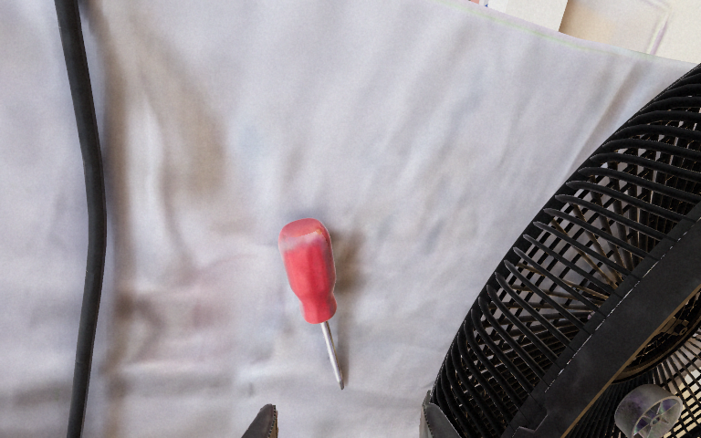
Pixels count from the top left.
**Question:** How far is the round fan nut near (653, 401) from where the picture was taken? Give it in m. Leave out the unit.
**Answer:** 0.272

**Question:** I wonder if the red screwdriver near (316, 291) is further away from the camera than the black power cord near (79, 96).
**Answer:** Yes

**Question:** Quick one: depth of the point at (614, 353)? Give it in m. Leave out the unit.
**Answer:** 0.087

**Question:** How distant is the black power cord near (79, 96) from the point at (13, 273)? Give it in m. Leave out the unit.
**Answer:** 0.076

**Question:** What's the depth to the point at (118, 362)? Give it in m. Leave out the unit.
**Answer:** 0.153

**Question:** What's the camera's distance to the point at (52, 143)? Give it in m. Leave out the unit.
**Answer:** 0.118

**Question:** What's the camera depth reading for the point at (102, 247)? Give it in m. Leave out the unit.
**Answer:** 0.128

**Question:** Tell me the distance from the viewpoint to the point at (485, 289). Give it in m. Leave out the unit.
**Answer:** 0.146

